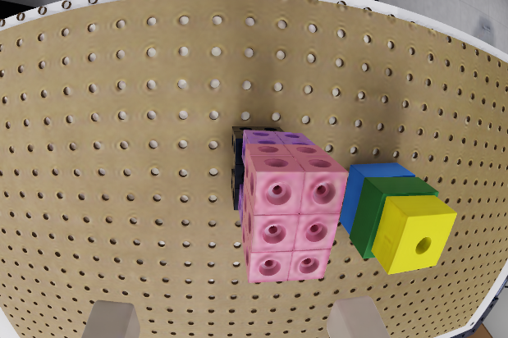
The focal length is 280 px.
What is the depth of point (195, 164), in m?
0.235
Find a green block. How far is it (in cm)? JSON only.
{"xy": [371, 185], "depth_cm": 19.3}
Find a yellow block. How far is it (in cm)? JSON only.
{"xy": [403, 233], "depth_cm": 15.4}
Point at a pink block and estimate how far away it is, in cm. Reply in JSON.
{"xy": [307, 208], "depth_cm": 11.6}
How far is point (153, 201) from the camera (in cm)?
25.0
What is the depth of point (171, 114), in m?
0.217
